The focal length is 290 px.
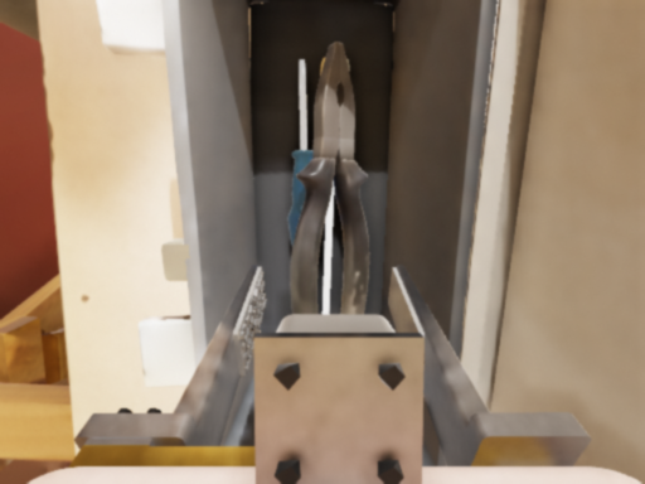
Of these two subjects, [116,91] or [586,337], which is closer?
[586,337]

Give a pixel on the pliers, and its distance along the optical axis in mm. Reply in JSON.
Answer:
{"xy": [333, 156], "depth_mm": 193}

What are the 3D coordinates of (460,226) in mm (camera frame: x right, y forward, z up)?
(66, 137, 8)

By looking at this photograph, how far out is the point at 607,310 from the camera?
3.90 inches

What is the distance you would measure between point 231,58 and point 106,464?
19.7 centimetres

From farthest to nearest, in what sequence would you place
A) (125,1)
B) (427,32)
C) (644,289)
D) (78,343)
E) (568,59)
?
(78,343) > (427,32) > (125,1) > (568,59) > (644,289)

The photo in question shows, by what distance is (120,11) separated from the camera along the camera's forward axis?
13.3cm

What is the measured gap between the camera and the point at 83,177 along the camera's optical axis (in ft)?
0.75

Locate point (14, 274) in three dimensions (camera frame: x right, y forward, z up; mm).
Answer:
(-1125, 1052, -117)

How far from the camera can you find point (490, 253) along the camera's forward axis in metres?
0.14

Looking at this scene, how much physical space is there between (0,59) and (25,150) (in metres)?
0.28

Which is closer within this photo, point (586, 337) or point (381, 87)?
point (586, 337)

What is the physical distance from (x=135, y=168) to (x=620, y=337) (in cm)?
29.5

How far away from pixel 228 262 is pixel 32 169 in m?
1.26

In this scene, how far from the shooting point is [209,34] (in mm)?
146

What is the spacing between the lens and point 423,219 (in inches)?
6.79

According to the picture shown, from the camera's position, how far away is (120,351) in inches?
10.17

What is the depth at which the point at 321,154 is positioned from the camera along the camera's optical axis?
0.19 m
